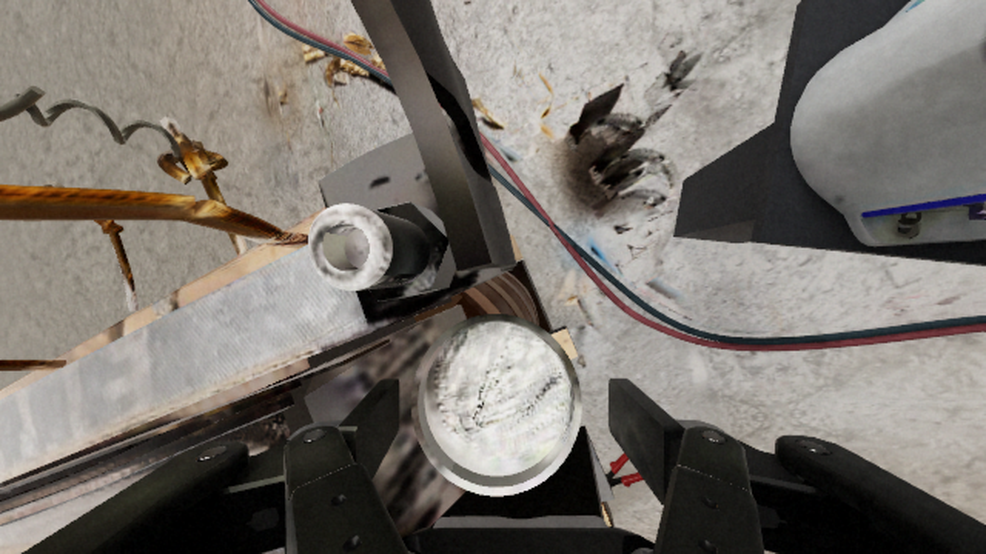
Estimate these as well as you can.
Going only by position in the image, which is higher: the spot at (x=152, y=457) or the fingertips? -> The fingertips
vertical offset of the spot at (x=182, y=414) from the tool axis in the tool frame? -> Down: 13 mm
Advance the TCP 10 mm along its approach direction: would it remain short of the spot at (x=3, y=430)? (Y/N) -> Y
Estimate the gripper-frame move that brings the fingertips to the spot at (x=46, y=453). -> Left: 227 mm / down: 39 mm / forward: 17 mm
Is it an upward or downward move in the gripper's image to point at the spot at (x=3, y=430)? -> Down
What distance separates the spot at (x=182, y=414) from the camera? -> 132 mm
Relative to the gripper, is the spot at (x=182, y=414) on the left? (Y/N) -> Y
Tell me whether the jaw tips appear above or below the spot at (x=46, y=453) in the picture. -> Above
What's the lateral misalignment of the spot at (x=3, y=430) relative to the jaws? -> Left: 259 mm
